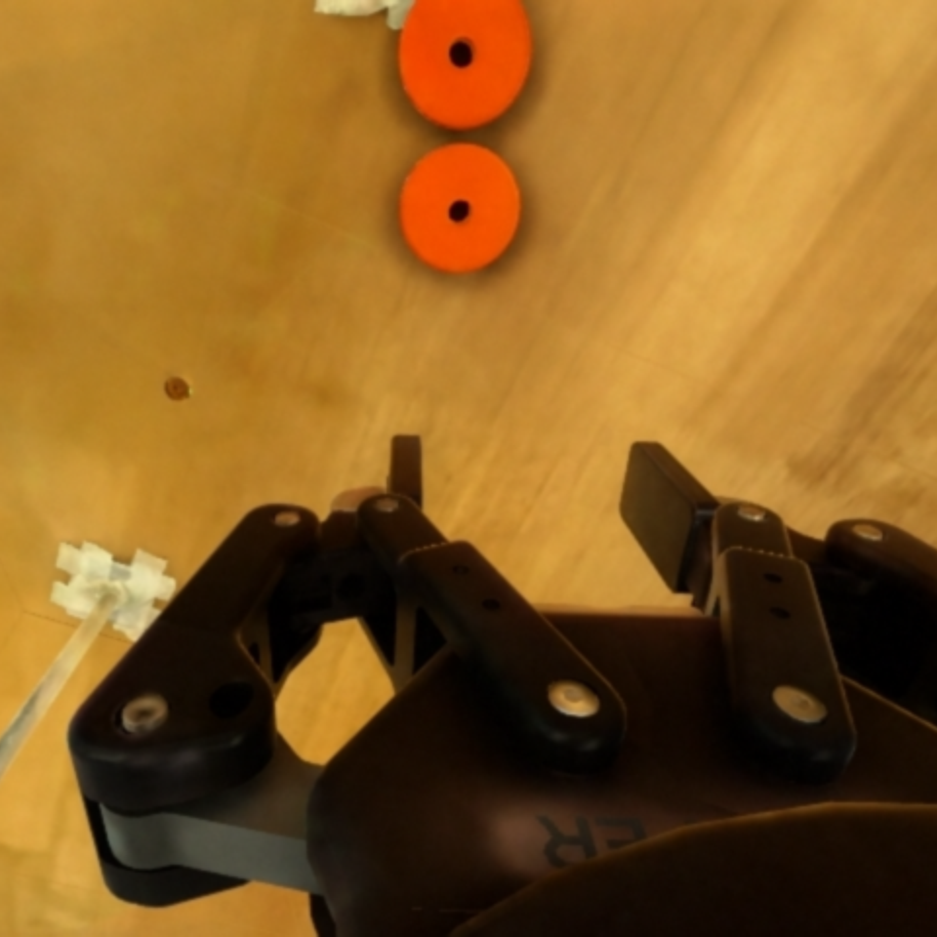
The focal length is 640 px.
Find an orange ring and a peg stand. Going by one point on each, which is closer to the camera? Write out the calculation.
Orange ring: at (422, 229), depth ≈ 19.8 cm
Peg stand: at (123, 590), depth ≈ 27.2 cm
Comparison: 19.8 < 27.2
Closer: orange ring
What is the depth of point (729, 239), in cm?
20.8
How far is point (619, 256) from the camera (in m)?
0.211
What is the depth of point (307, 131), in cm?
19.5
